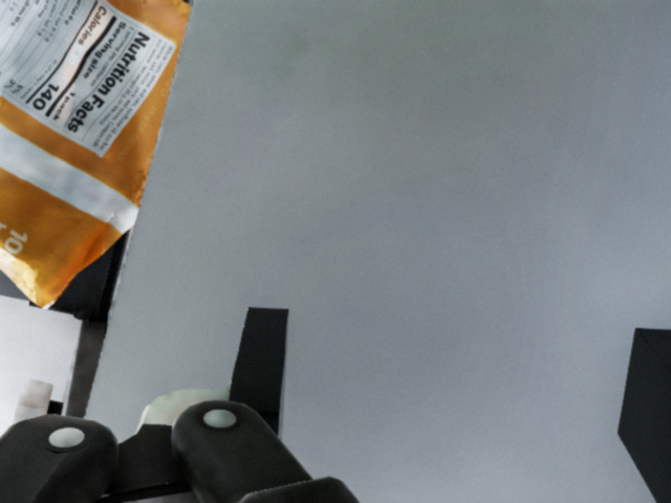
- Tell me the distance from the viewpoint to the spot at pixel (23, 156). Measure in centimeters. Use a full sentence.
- Relative to the camera, the spot at pixel (23, 156) sits at a depth of 35.1 cm.
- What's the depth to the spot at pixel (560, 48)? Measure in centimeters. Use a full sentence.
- The spot at pixel (560, 48) is at a depth of 22.2 cm.
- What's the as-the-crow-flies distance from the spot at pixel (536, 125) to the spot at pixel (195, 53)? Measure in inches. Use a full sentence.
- The distance from the spot at pixel (536, 125) to the spot at pixel (195, 53) is 3.2 in.
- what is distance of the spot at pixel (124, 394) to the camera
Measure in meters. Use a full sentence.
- The spot at pixel (124, 394) appears at a camera distance of 0.234 m.
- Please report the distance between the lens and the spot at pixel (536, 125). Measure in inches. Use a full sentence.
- In this image, the depth of the spot at pixel (536, 125) is roughly 8.9 in.
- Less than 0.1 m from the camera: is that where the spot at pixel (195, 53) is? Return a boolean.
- False
